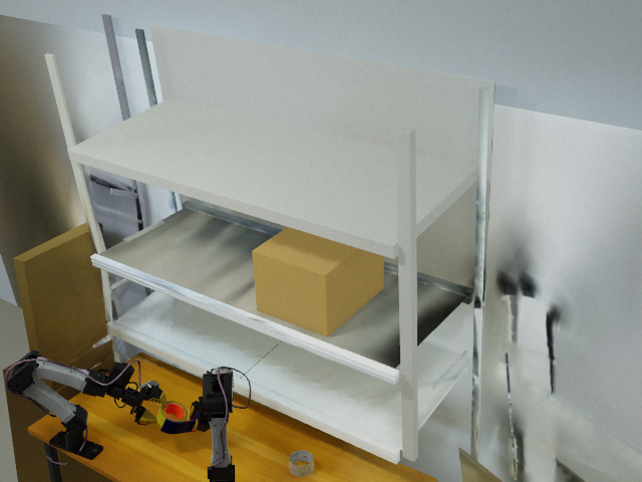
Q1. I need the actual distance from the clear tape roll seen at column 293, row 467 to the white shelving rack seen at column 211, row 147, not the on-screen one. In feet, please. Leave out the unit.
A1. 3.8

Q2. Work out how far the brown rectangular slab seen at column 48, row 287 is from the camera's viewpoint. In feet, please. Leave out the unit.
A2. 10.3

Q3. Give me the depth of the clear tape roll seen at column 293, row 467. In feet, please. Leave out the unit.
A3. 9.2

Q4. Tell me the distance between the surface at column 130, row 328 and the brown rectangular slab seen at column 48, row 287. In feet, please. Leave out the unit.
A4. 1.4

Q5. Tell me the distance between the surface at column 84, row 316 and the surface at column 300, row 411. In feet, please. Leave out the unit.
A5. 3.4

Q6. Please tell me the depth of the surface at column 223, row 183 as seen from the camera. In feet, please. Leave out the unit.
A6. 8.8

Q7. What distance separates the surface at column 130, row 328 from the camera? In feet, please. Leave out the unit.
A7. 11.1

Q8. Checking: how far is the surface at column 300, row 411 from my camera right now? In feet, please. Leave out the unit.
A8. 9.5

